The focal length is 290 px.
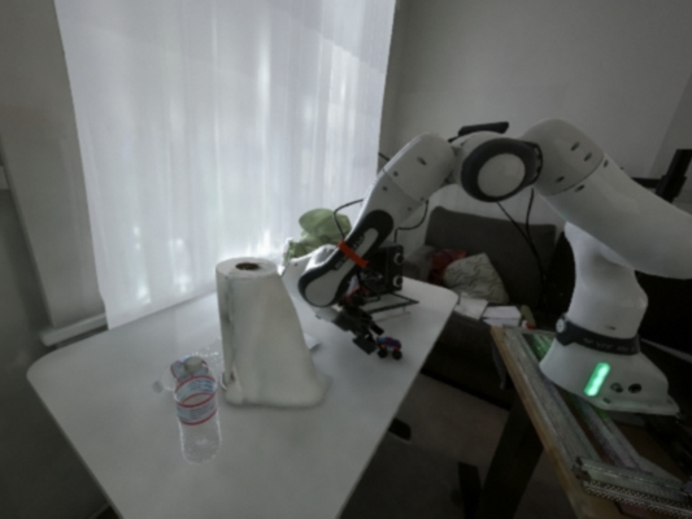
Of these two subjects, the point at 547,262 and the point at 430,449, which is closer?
the point at 430,449

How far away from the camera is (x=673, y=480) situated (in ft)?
1.698

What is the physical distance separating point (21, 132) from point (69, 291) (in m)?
0.396

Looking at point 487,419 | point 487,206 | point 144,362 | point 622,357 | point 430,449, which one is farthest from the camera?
point 487,206

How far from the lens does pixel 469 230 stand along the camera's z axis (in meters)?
2.204

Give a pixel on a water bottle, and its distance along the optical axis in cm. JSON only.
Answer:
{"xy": [195, 449], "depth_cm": 46.7}

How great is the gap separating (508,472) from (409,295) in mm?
607

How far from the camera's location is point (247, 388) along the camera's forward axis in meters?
0.601

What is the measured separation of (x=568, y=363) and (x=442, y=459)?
37.83 inches

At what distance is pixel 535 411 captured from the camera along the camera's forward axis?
686 millimetres

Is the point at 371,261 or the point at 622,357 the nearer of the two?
the point at 622,357

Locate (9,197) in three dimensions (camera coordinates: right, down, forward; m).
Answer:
(-0.792, -0.146, 0.627)

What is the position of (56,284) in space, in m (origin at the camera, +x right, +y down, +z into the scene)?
(-0.761, 0.066, 0.709)

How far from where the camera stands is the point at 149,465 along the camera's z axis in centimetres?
47.3

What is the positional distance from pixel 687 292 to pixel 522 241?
2.594 feet

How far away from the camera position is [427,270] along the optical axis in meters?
2.050

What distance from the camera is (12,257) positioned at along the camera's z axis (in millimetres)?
653

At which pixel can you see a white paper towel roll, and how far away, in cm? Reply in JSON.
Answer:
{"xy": [271, 327], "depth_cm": 58.8}

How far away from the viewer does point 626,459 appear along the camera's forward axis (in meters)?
0.550
